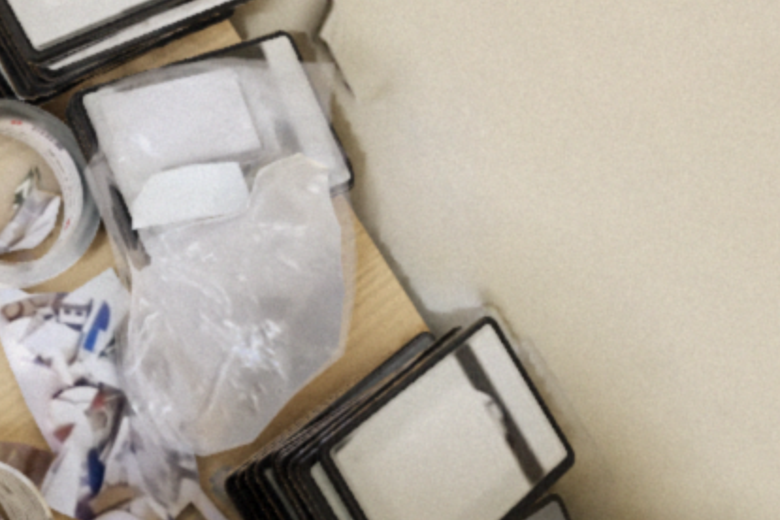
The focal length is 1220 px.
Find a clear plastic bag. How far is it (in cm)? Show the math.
Position in the image: (249, 206)
Edges: (200, 60), (256, 436)
Size in pixels = sqrt((256 - 200)**2 + (436 - 60)**2) = 380 px
Actual size ~ 20.7 cm
Distance = focal length * actual size / size in pixels = 1220 * 20.7 / 380 = 66.5 cm
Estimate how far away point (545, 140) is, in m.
0.68
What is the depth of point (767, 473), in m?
0.67
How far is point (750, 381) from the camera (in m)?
0.65
